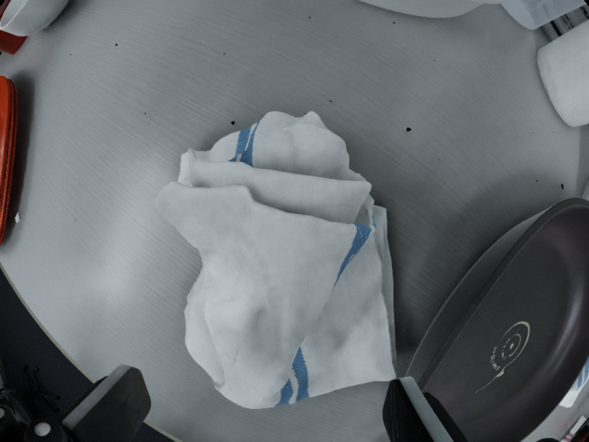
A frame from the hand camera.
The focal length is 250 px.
(1) So how far away from us is point column 77, row 156 in this picture? (Unit: millimetres) Write numbers in words.
Solution: One hundred sixty-five millimetres
(2) Along the approach vector, what's the offset from the TCP to point column 81, row 54? (Unit: millimetres) Write numbers in words.
Solution: Ninety-one millimetres
(3) If the hand keeps moving straight where it points, how far until the fingertips are level with point column 255, row 285? (Unit: millimetres) Write numbers in words.
Solution: Fourteen millimetres
(4) how much sideways and how much vertical for the gripper to target point column 81, row 54
(Unit: millimetres) Write numbers in words.
Solution: Left: two hundred seventeen millimetres, up: two hundred thirty-two millimetres
(5) Determine, in the wrist camera frame, whether the TCP must shift up or down to point straight at point column 255, row 285.
Solution: Up
(6) Is point column 77, row 156 right of the gripper or left of it?
Solution: Left
